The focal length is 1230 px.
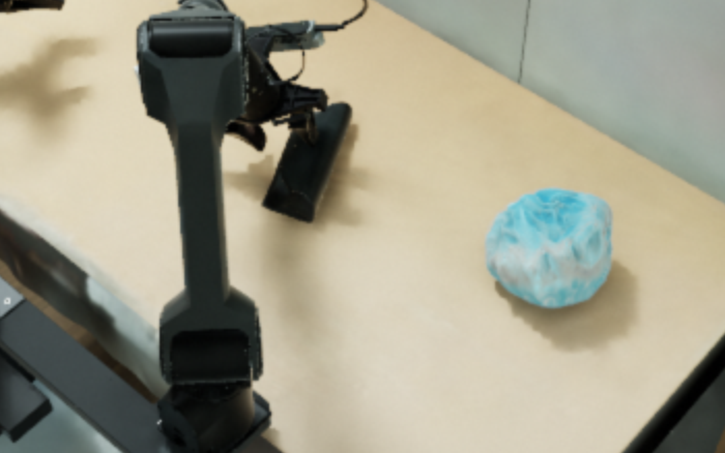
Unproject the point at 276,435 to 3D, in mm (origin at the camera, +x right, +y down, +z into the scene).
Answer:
(-93, 226, 1320)

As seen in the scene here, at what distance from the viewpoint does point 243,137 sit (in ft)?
4.987

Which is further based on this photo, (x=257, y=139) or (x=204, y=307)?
(x=257, y=139)

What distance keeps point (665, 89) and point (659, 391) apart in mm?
373

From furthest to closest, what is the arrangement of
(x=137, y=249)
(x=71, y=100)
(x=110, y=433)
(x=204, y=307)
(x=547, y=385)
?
(x=71, y=100), (x=137, y=249), (x=547, y=385), (x=110, y=433), (x=204, y=307)

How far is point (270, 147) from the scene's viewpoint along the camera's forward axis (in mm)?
1585

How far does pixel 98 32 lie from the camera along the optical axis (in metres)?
1.723

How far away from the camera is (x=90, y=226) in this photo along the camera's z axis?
150.3 centimetres

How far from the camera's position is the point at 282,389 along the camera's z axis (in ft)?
4.449

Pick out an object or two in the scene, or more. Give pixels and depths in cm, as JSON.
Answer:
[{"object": "blue mesh bath puff", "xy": [539, 263], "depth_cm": 135.4}, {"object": "black curved container", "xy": [288, 189], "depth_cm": 150.9}]

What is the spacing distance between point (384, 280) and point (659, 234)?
1.113ft

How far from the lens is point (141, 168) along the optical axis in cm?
156.3

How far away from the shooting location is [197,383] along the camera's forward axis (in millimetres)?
1192

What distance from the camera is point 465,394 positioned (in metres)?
1.353

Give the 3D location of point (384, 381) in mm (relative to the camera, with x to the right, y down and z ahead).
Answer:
(24, 173, 1363)

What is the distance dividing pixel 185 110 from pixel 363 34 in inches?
26.80

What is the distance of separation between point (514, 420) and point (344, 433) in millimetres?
185

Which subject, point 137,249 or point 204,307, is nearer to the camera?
point 204,307
